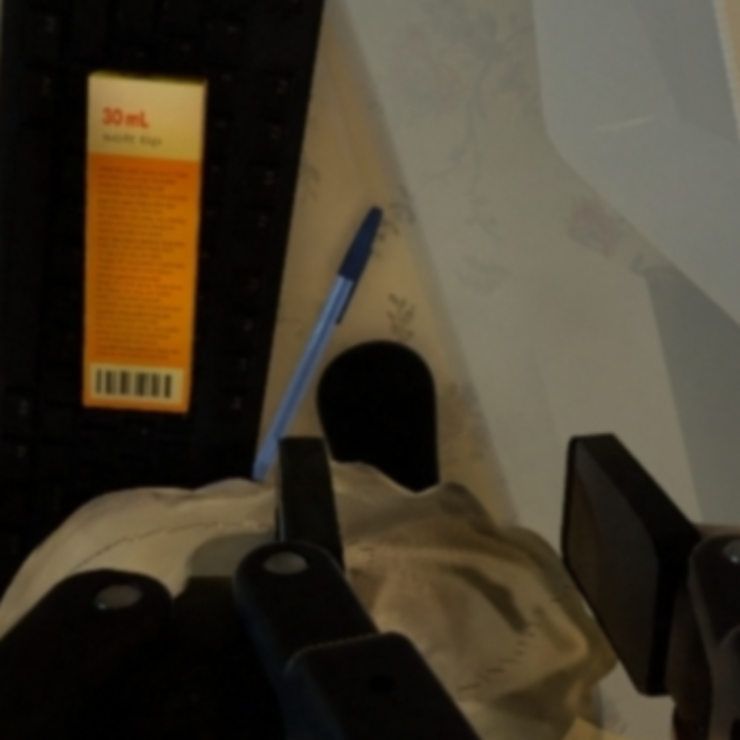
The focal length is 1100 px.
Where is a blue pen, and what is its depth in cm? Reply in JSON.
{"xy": [287, 409], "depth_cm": 52.5}
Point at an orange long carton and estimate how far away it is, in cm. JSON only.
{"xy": [139, 112], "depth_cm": 40.8}
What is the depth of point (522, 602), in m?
0.47
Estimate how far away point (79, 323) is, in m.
0.48
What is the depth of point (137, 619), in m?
0.11
